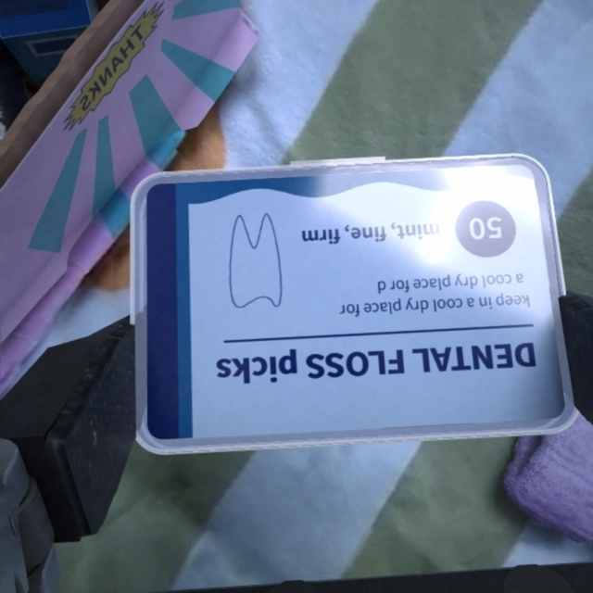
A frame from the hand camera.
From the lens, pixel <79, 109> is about 0.17 m away.
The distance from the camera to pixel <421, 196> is 0.10 m.
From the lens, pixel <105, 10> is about 0.16 m away.
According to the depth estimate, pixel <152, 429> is 0.10 m from the camera.
